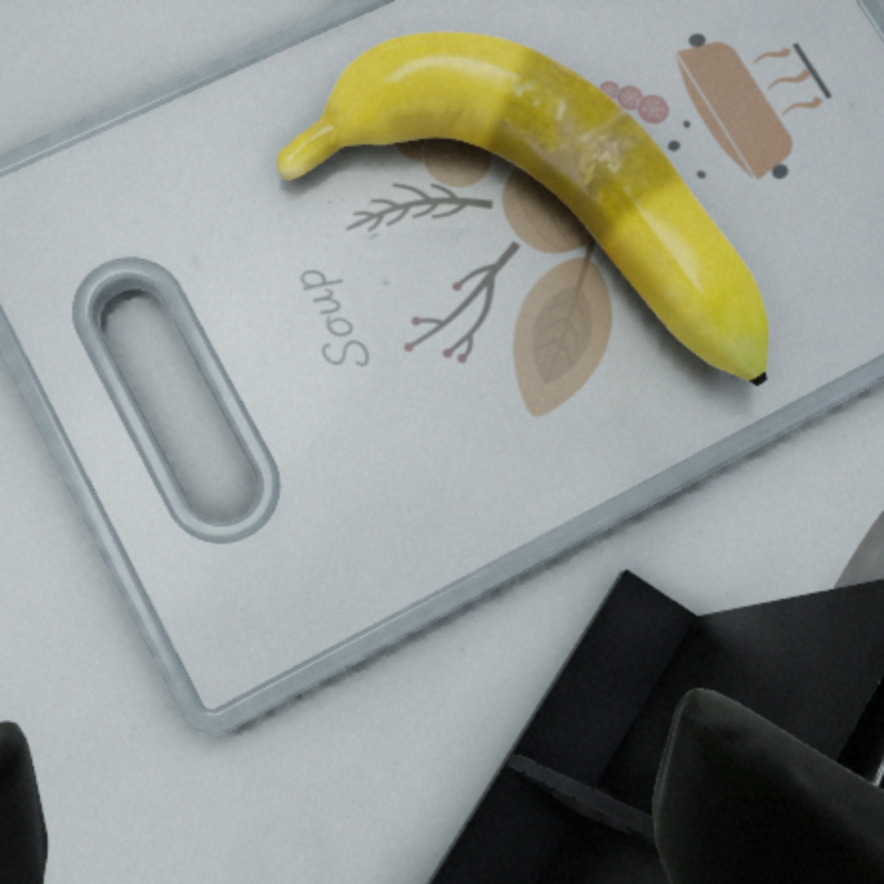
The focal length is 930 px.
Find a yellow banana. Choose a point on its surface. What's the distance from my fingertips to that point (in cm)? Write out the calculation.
Where the fingertips would meet: pixel (357, 770), depth ~ 11.9 cm
Yellow banana: pixel (466, 101), depth ~ 32.0 cm
Ahead = object depth - fingertip depth = 32.0 - 11.9 = 20.1 cm
Right of the fingertips ~ 4.1 cm
Down from the fingertips ~ -18.2 cm
Straight-line distance = sqrt(ahead**2 + right**2 + down**2) = sqrt(20.1**2 + 4.1**2 + (-18.2)**2) = 27.4 cm
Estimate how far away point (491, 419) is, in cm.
33.2
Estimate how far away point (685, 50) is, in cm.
36.0
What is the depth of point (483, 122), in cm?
32.3
